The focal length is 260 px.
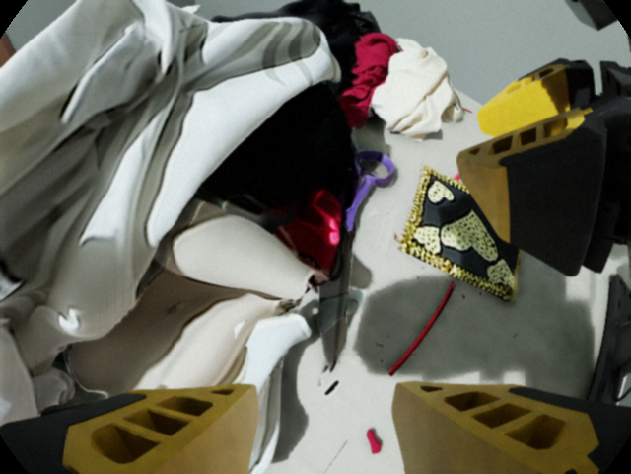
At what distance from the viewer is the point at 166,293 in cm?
10.0

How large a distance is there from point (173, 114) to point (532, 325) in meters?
0.30

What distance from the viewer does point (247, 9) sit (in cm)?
110.5

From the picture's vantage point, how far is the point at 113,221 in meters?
0.07

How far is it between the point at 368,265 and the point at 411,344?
0.07m

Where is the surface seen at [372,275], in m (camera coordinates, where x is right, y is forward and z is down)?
(0.043, 0.188, 0.029)

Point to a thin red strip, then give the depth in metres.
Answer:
(415,344), 0.163 metres

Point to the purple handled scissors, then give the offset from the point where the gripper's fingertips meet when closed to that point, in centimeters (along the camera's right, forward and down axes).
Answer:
[334,313], offset (1.0, 10.2, 0.2)

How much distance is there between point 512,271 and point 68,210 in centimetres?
30.1

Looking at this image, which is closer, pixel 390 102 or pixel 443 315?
pixel 443 315

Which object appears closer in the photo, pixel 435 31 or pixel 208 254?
pixel 208 254

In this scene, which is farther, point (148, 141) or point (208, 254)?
point (208, 254)

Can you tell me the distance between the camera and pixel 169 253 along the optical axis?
97 mm

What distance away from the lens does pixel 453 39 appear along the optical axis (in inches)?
26.44

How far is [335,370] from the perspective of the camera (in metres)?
0.16

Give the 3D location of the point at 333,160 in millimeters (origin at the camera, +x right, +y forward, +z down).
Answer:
(15, 201, -62)

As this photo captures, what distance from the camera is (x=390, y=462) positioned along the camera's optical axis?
0.13m

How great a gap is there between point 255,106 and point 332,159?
0.343 ft

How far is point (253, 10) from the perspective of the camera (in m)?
1.09
